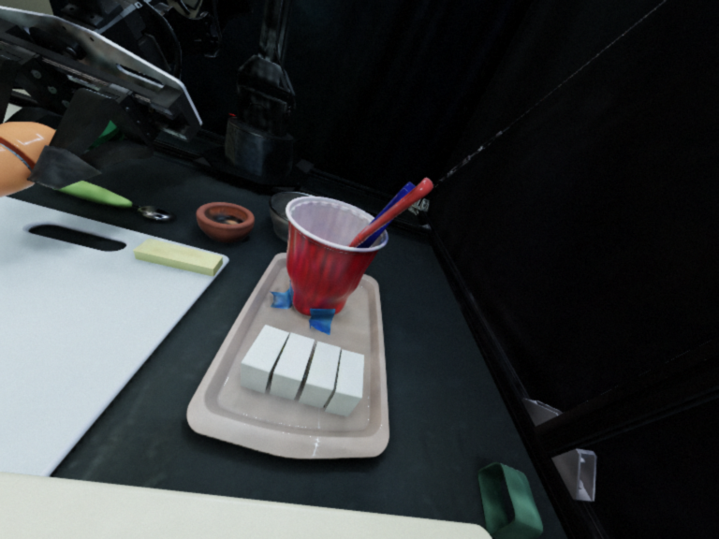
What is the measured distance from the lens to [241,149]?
43.8cm

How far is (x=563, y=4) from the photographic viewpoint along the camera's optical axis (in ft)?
1.218

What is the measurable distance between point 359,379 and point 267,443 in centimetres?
7.4

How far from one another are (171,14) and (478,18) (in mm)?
570

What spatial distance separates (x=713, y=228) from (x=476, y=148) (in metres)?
0.412

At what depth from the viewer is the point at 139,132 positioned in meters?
0.200

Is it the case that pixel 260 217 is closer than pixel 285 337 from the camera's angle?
No

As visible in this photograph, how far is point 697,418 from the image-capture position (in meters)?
0.152

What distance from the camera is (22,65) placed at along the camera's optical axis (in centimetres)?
17.3

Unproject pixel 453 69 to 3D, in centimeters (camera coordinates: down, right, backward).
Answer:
(-45.3, 21.3, -52.0)

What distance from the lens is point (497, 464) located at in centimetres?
17.9

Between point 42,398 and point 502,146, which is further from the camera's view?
point 502,146

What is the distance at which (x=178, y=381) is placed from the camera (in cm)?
17.5

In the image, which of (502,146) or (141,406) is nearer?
(141,406)

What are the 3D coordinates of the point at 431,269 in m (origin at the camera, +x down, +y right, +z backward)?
(-0.001, 0.140, -0.450)

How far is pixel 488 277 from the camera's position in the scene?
36.9 centimetres

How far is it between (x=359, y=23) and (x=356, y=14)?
0.021m
